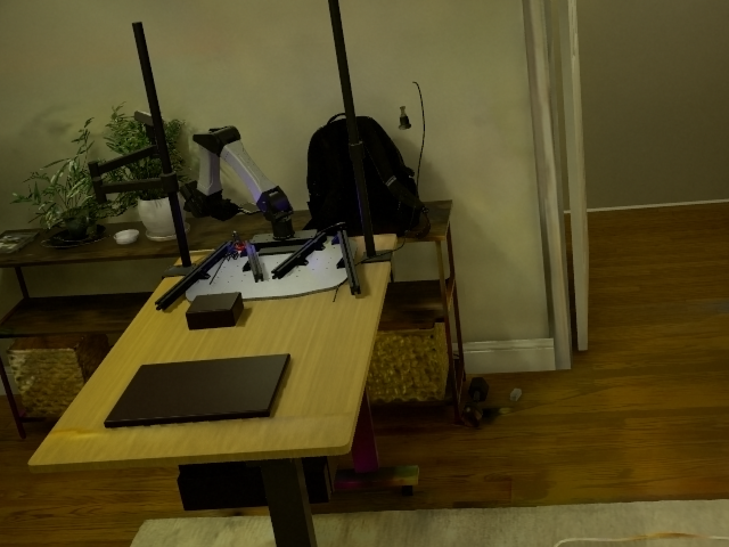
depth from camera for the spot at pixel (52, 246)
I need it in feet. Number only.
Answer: 12.5
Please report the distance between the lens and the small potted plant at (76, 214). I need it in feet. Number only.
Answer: 12.8
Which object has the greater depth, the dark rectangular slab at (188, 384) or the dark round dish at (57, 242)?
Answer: dark round dish
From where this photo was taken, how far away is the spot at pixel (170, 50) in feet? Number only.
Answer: 12.2
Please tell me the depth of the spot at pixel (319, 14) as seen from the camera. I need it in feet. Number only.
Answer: 11.8
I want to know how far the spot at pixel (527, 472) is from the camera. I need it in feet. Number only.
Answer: 11.3
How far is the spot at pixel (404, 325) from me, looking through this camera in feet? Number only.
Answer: 13.0
